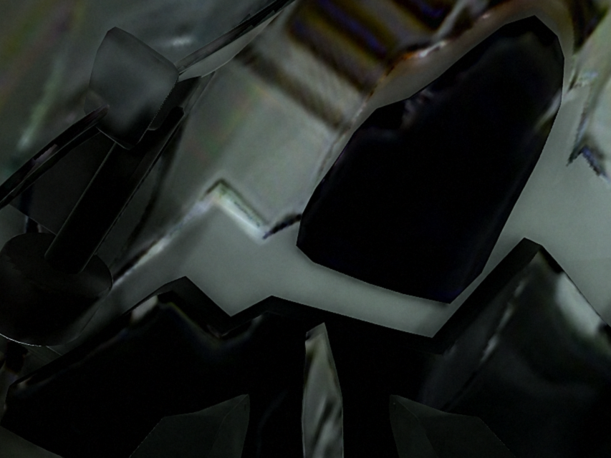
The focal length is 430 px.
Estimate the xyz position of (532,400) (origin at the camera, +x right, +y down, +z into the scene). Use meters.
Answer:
(0.065, 0.049, 0.122)

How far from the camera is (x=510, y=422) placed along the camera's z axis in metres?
0.123

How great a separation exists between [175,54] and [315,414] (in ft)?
0.314

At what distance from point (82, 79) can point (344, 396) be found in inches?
3.95

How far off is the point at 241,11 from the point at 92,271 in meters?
0.082

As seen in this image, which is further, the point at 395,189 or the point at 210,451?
the point at 395,189

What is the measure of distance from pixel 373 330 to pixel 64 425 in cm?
10.0

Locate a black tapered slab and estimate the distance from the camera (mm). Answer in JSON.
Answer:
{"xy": [433, 238], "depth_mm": 119}

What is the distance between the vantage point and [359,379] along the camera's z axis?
122 mm

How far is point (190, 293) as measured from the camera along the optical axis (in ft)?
0.412

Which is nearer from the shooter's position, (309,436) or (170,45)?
(170,45)

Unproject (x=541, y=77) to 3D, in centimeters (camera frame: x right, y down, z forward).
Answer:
(6.2, -4.0, 11.1)

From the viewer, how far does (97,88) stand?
3.11 inches

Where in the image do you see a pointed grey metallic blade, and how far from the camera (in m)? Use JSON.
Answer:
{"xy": [327, 434], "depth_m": 0.121}

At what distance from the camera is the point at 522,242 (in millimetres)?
124

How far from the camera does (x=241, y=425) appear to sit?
10.3 centimetres

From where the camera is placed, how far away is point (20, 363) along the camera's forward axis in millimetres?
141

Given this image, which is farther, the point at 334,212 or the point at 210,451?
the point at 334,212

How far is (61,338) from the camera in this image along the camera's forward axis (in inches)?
4.57
